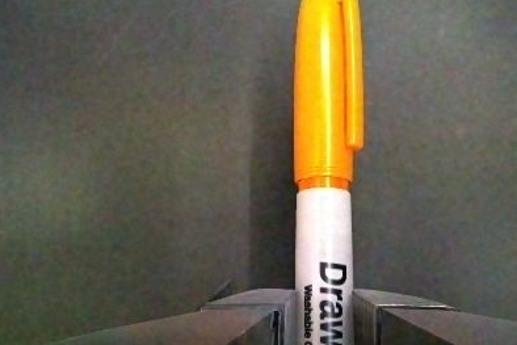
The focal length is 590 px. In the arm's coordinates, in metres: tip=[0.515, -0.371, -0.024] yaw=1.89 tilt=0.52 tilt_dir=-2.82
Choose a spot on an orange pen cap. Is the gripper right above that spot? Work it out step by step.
Orange pen cap: pixel (330, 131)
Going straight down, the gripper lands at: (320, 310)
Gap right in the image ≈ 0.001 m
Gap up in the image ≈ 0.036 m
Image right, in the arm's axes = (cos(yaw), sin(yaw)) = (cos(1.89), sin(1.89)) = (-0.314, 0.949)
Image up, in the arm's axes = (-sin(yaw), cos(yaw)) = (-0.949, -0.314)
Move = gap right × image right + gap up × image up = 0.001 × (-0.314, 0.949) + 0.036 × (-0.949, -0.314) = (-0.034, -0.010) m
Target = tip + move = (0.515, -0.371) + (-0.034, -0.010) = (0.481, -0.381) m
Length of the move = √((-0.034)² + (-0.010)²) = 0.035 m
Lined up (within 0.02 m)? 0.035 ≥ 0.02, so no
